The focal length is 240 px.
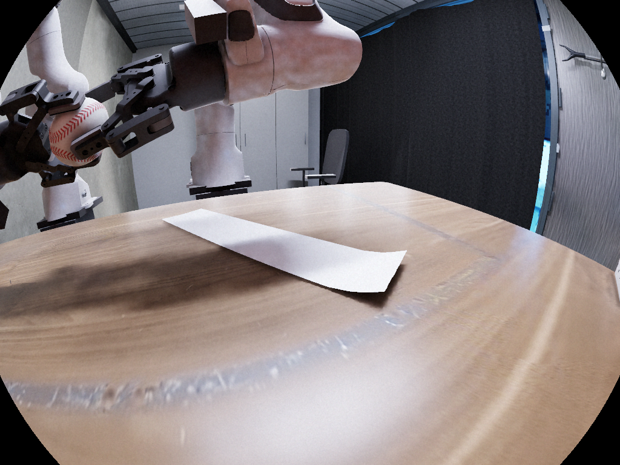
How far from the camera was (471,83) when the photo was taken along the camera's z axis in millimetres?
1134

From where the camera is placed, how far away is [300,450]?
0.071 metres

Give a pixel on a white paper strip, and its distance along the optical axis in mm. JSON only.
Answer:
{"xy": [341, 262], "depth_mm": 227}

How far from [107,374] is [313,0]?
0.387 meters

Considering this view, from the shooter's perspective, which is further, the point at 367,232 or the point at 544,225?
the point at 544,225

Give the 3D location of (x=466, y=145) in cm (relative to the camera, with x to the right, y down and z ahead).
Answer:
(111.5, -62.3, 133.8)

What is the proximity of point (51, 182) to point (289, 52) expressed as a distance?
32.4cm

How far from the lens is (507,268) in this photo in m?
0.203

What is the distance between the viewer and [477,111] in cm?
117.5

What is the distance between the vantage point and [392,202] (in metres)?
0.458

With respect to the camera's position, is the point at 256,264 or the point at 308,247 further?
the point at 308,247

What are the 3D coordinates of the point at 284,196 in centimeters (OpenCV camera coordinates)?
(-5.4, -7.7, 49.7)

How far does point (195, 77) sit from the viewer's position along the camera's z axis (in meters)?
0.162

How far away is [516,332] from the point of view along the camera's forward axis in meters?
0.118

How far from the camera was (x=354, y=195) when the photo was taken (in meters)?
0.511

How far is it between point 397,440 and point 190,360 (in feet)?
0.397

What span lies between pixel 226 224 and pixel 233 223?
1.2 cm

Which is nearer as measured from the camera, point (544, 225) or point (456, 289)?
point (456, 289)
